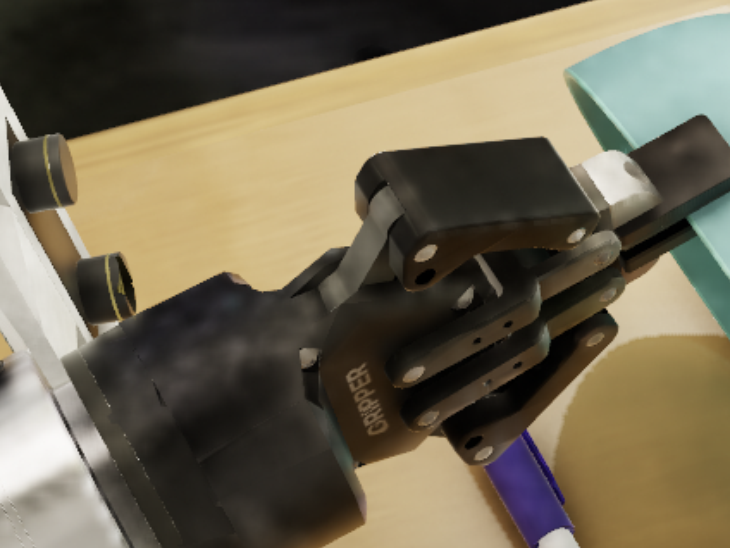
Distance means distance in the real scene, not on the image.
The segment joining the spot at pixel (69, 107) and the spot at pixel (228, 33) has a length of 0.073 meters.
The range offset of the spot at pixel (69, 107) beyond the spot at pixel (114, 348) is 0.436 meters.
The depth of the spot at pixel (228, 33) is 1.123 meters.
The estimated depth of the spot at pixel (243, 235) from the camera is 0.902 meters.
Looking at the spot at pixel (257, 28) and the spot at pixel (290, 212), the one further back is the spot at pixel (257, 28).
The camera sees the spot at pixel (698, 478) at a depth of 0.841 meters.
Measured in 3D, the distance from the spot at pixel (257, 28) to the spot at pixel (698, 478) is 0.359 meters.
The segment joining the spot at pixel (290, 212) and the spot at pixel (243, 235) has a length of 0.018 meters.
